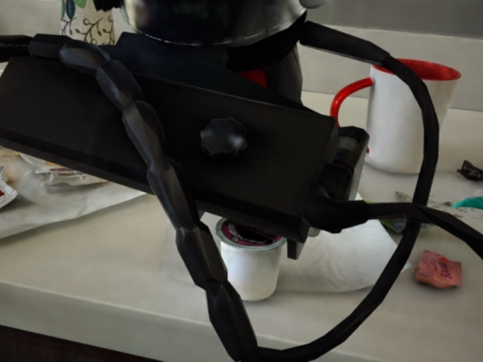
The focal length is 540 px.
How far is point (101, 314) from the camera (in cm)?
36.4
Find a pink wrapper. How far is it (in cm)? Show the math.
Position in the image: (444, 274)
Edge pixels: (418, 263), (462, 278)
Apparent size = sqrt((462 - 418)**2 + (278 - 263)**2) = 46 px
Physical size ~ 3.5 cm
Distance from the camera = focal length * physical size / apparent size = 540 * 3.5 / 46 = 41.1 cm
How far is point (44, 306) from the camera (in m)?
0.373
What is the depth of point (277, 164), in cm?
16.4
